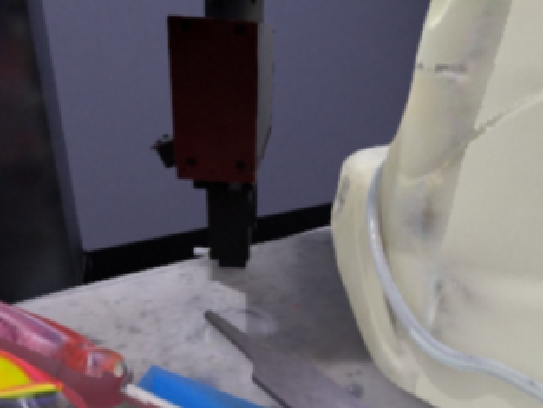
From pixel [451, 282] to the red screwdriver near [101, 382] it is 17.4 centimetres.
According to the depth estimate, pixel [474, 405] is 19.8 centimetres from the camera.
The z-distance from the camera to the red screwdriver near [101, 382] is 20.0 centimetres.
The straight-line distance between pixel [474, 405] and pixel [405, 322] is 5.1 centimetres.
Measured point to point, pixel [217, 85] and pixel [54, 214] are 41.9 centimetres apart.
